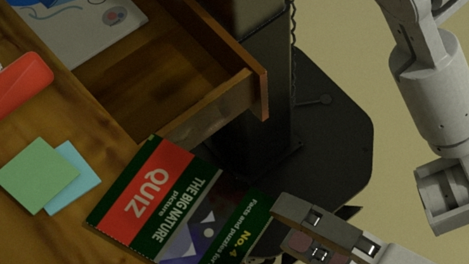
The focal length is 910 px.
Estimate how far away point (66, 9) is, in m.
1.68
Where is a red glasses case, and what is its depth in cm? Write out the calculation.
Location: (15, 89)
Opposite edges: (4, 67), (28, 99)
Size in the image = √((28 - 4)² + (99 - 67)²) = 40 px
True size ≈ 6.0 cm
Distance = focal length · true size / size in the image = 910 · 6.0 / 40 = 136.5 cm
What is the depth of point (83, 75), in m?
1.63
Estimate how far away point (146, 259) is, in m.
1.35
